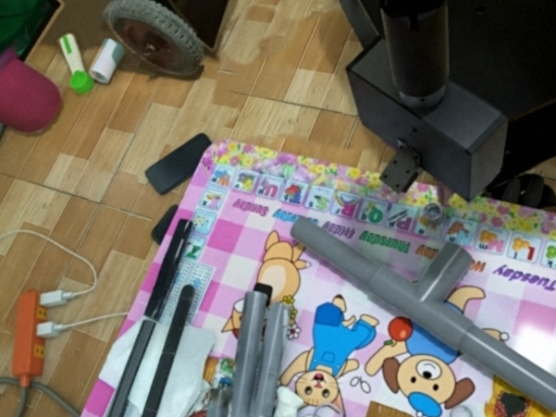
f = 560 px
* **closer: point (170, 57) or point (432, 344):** point (432, 344)
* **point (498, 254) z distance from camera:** 63.1 centimetres
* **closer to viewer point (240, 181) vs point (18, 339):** point (240, 181)
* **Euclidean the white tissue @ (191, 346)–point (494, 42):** 58.2 centimetres
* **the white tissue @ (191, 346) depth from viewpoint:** 69.9 centimetres
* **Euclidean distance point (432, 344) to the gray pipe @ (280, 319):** 17.9 centimetres
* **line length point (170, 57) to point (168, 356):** 83.3 centimetres
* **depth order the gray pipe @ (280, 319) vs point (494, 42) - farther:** point (494, 42)
